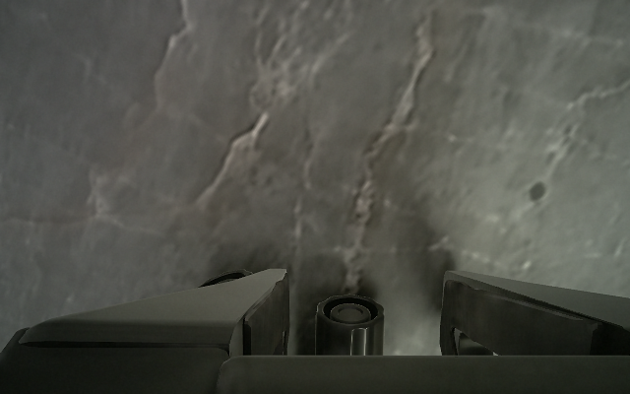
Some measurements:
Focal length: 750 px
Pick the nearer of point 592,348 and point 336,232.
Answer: point 592,348
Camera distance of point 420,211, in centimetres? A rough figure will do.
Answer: 14
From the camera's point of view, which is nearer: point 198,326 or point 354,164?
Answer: point 198,326
